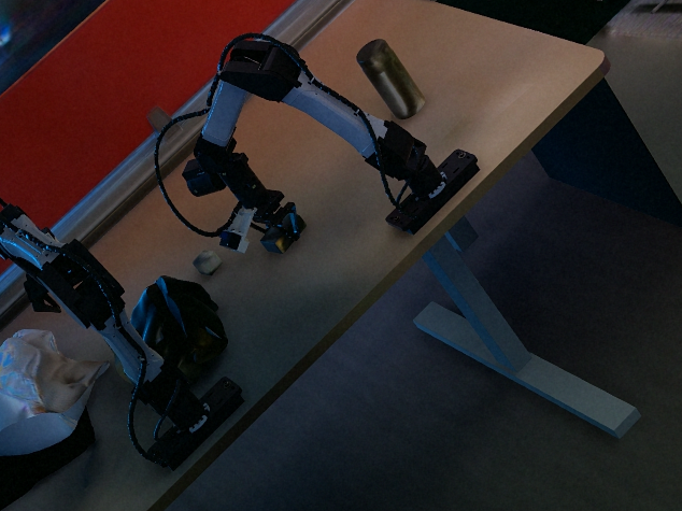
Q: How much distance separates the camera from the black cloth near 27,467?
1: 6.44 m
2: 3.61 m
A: 2
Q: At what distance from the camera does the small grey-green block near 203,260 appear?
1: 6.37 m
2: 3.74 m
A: 2
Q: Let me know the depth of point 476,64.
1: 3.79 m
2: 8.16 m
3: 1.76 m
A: 1
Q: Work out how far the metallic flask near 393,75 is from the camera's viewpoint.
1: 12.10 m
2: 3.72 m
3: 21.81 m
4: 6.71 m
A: 2
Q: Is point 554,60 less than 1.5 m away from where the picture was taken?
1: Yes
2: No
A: 2
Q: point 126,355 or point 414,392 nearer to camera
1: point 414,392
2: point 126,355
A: 2
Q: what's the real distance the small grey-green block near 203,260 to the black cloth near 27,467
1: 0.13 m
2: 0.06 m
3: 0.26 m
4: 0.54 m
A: 4
